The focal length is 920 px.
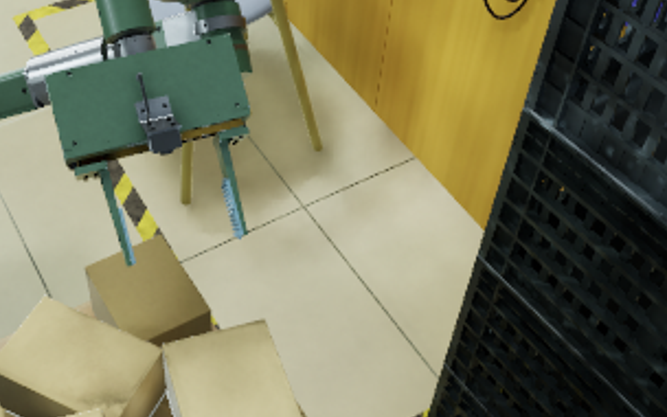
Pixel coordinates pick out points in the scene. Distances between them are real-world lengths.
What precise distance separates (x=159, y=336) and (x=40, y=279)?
3.616 feet

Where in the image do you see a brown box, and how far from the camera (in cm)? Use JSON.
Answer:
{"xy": [224, 402], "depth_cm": 74.2}

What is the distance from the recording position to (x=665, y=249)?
3.383 feet

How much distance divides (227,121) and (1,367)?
0.302 meters

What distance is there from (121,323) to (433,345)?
1059 millimetres

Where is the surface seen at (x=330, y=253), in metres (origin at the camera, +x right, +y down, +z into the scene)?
(-0.010, 0.096, 2.019)

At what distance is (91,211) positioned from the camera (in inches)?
80.83

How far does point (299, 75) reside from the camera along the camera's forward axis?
1.965 m

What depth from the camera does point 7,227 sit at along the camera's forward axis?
201.0 centimetres

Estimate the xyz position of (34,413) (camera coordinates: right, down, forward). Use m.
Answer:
(-0.272, 0.187, 0.829)

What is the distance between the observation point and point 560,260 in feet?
4.373

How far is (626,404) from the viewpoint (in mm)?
1205

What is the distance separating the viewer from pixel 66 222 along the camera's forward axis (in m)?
2.029

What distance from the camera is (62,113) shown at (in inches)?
27.72
